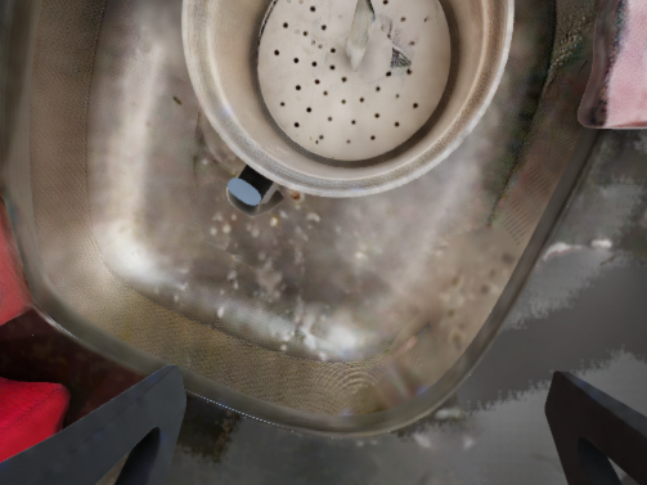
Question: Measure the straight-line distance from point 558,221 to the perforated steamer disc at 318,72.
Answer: approximately 0.165 m

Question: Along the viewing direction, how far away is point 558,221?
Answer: approximately 0.216 m

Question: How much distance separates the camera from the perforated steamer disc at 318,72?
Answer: approximately 0.250 m

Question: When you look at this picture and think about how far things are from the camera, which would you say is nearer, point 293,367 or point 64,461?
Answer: point 64,461

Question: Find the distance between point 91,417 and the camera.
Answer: approximately 0.079 m

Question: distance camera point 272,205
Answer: approximately 0.287 m

